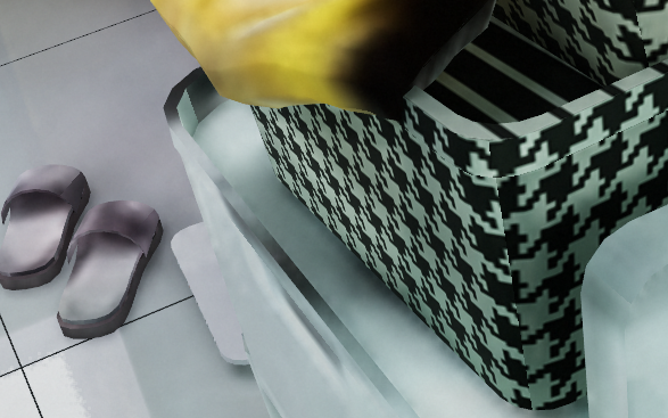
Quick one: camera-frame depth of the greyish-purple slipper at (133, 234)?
Around 152.8 centimetres
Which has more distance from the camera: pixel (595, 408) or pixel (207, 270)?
Pixel (207, 270)
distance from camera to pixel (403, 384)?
Around 67.2 centimetres
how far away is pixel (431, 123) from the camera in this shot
Around 54.1 centimetres
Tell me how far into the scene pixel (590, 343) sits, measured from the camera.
Around 52.9 centimetres
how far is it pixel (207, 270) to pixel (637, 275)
Around 101.9 centimetres
